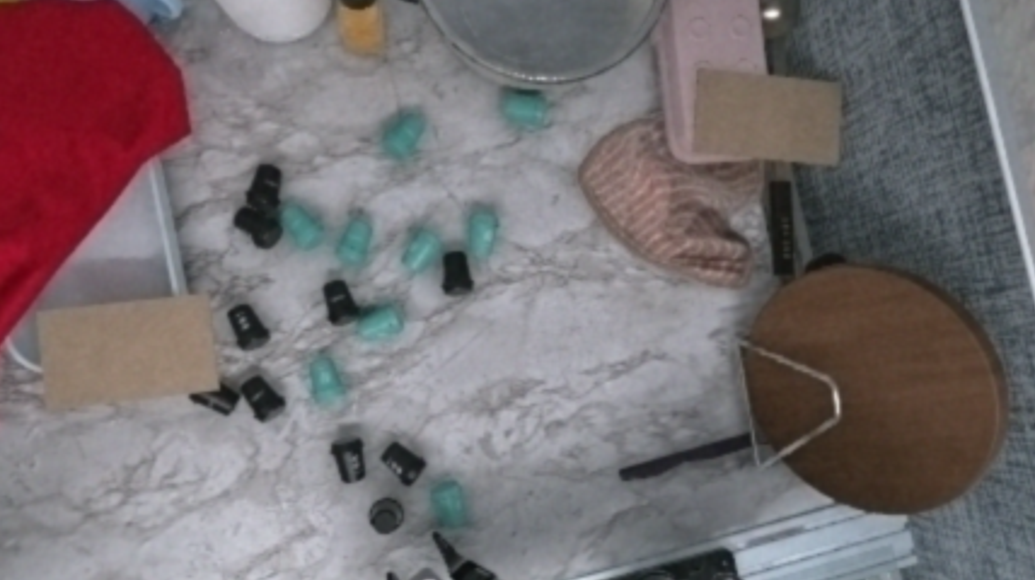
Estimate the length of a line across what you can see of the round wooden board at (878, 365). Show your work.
Real size: about 24.0 cm
Edges: (849, 263), (920, 512)
Apparent size = sqrt((920 - 849)^2 + (512 - 263)^2) = 259 px
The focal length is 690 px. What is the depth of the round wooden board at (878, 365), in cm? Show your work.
Depth = focal length * real size / apparent size = 690 * 24.0 / 259 = 63.9 cm
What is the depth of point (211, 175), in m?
0.730
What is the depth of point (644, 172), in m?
0.776
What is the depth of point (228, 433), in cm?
72.2
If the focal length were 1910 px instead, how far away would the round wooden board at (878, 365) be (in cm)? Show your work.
Depth = focal length * real size / apparent size = 1910 * 24.0 / 259 = 177.0 cm
